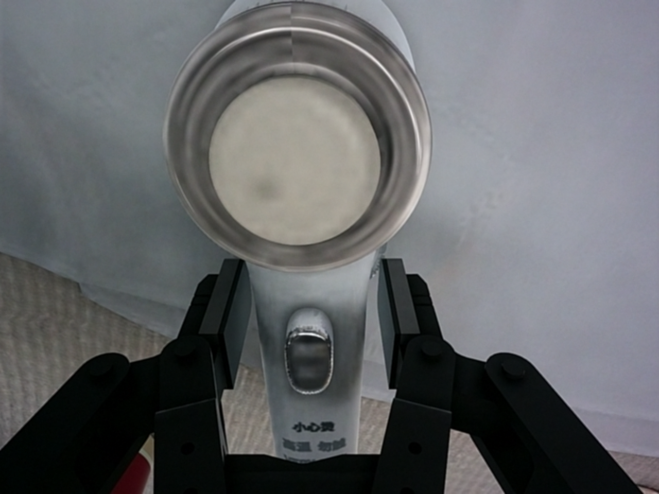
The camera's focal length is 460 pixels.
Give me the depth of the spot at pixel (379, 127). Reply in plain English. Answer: Roughly 8.4 cm from the viewpoint.
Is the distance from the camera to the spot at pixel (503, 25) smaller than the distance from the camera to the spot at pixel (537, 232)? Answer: yes
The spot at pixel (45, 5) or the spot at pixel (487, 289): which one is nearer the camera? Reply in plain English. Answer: I'd say the spot at pixel (45, 5).
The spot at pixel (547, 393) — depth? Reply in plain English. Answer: Its depth is about 10.1 cm.
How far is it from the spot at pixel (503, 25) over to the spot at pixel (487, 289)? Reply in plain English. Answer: Just about 12.7 cm.
